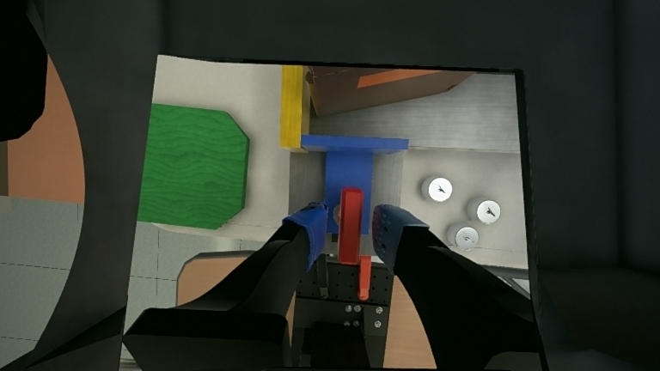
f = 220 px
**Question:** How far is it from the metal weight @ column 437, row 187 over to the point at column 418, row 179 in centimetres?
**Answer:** 2.1

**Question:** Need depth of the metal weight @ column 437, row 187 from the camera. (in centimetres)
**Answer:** 21.2

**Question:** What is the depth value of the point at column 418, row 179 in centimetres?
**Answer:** 22.7

